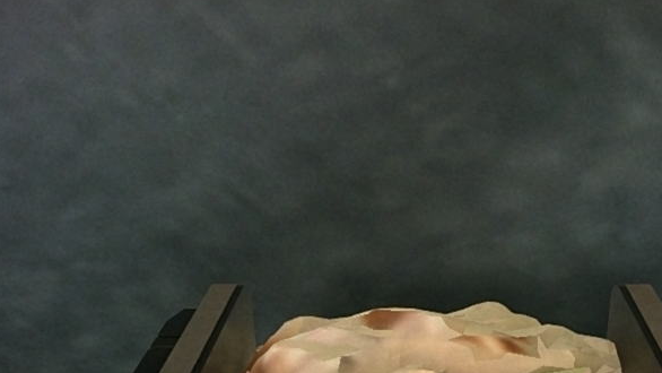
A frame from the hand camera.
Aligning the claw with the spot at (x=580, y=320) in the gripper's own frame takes 38 millimeters to the right and 16 millimeters down.
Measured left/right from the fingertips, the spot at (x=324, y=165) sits 22 millimeters to the left.
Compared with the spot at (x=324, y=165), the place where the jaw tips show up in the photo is lower.
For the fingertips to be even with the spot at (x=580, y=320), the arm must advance 28 millimeters.
